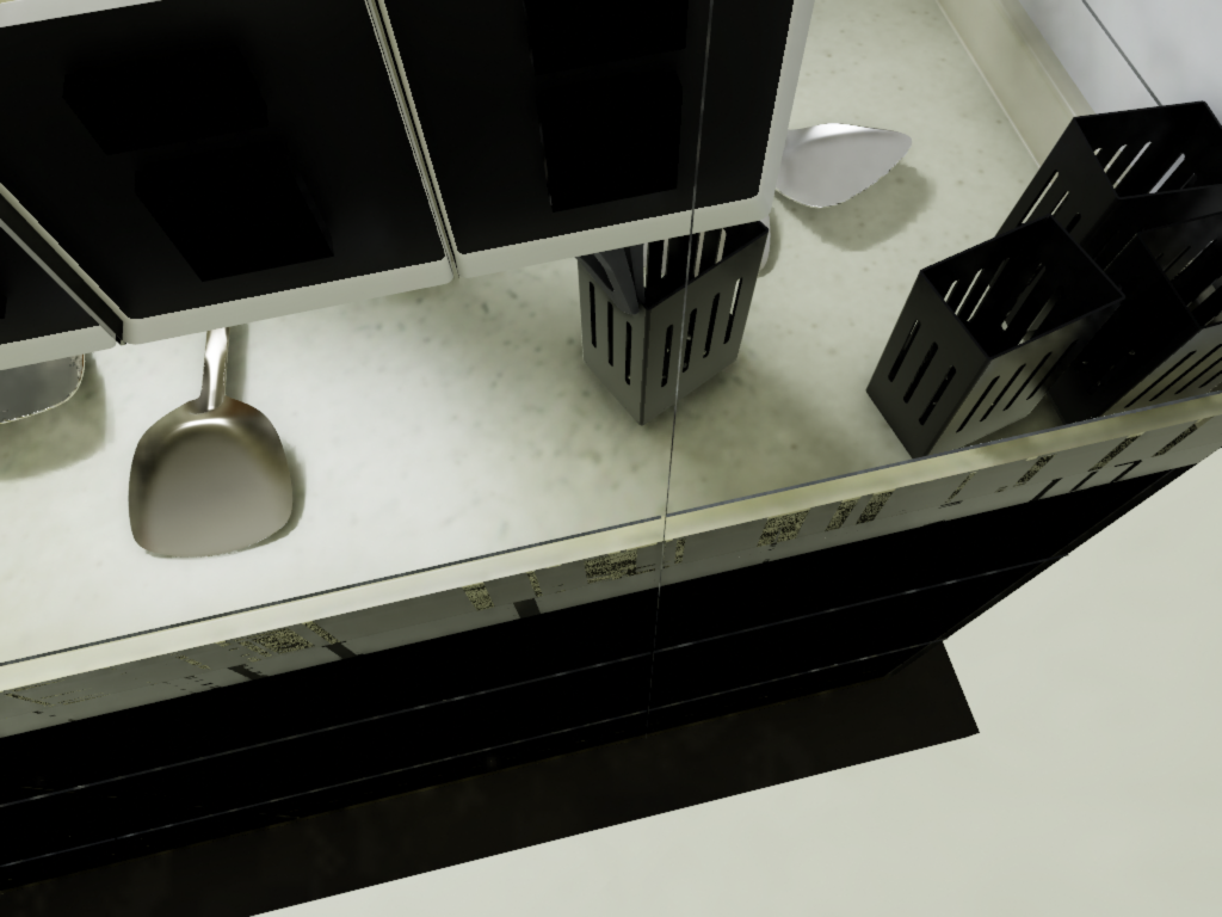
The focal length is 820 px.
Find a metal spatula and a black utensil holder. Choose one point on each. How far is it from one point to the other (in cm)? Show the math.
Metal spatula: at (229, 473), depth: about 49.5 cm
Black utensil holder: at (911, 392), depth: about 52.6 cm
Offset in the image plane: about 42.5 cm
Depth offset = 52.6 - 49.5 = 3.1 cm
Straight-line distance = sqrt(offset in the image plane^2 + depth offset^2) = sqrt(42.5^2 + 3.1^2) = 42.6 cm
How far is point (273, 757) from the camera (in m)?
0.74
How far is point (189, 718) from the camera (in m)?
0.56
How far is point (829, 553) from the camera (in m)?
0.55
